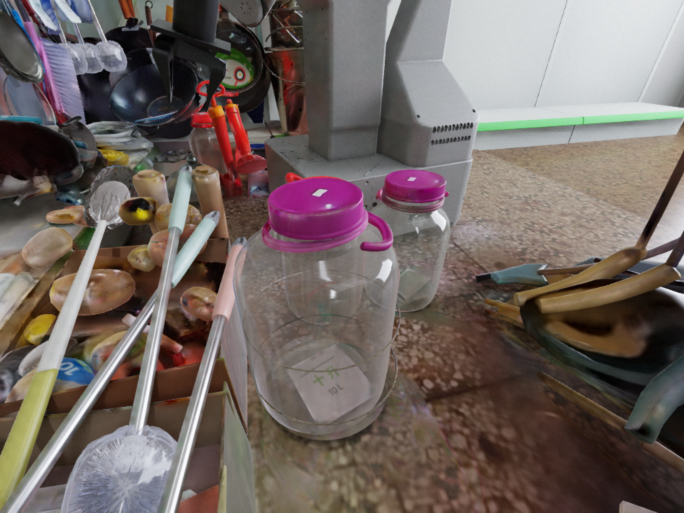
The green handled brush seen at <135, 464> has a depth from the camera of 0.267 m.
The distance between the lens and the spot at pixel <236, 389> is 0.474 m.
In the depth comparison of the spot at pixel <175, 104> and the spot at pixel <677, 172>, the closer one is the spot at pixel <677, 172>.
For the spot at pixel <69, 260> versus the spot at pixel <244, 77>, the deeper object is the spot at pixel <244, 77>.
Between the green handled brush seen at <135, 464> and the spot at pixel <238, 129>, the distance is 1.293 m.
